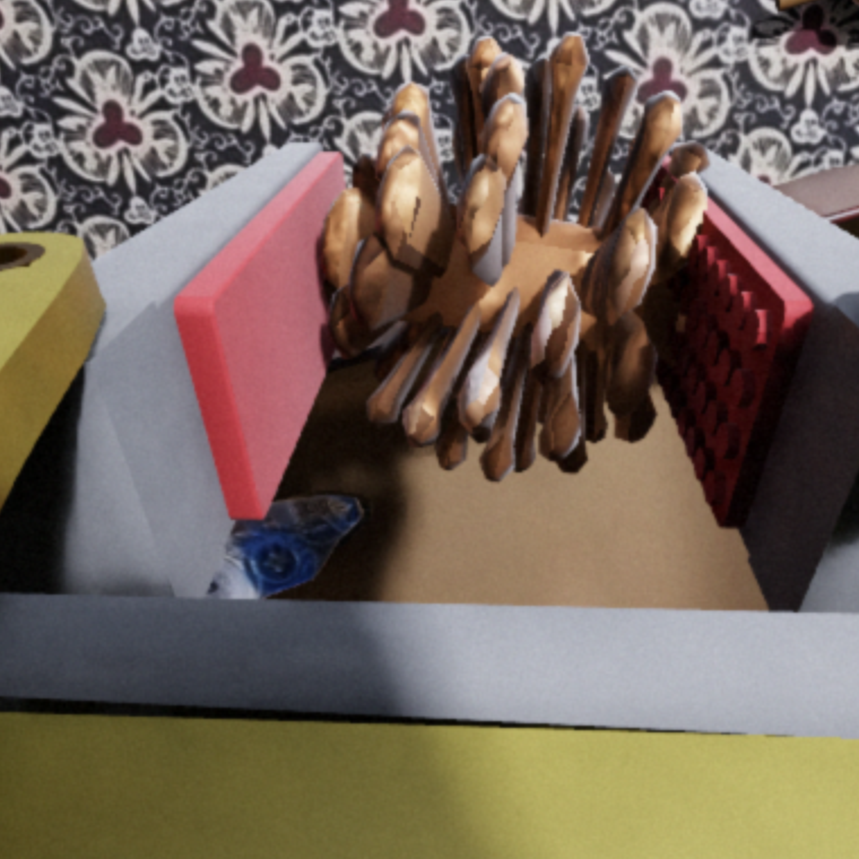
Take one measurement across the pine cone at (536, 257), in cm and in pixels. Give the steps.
Physical size ~ 3.9 cm
Endpoints: (325, 218), (666, 281)
Size in pixels = sqrt((666 - 325)**2 + (281 - 218)**2) = 347 px
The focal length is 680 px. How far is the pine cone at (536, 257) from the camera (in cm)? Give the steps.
Distance from the camera = focal length * physical size / size in pixels = 680 * 3.9 / 347 = 7.6 cm
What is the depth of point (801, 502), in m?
0.051
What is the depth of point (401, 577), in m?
0.283
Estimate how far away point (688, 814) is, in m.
0.018
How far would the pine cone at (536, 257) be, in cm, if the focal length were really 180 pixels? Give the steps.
Distance from the camera = focal length * physical size / size in pixels = 180 * 3.9 / 347 = 2.0 cm
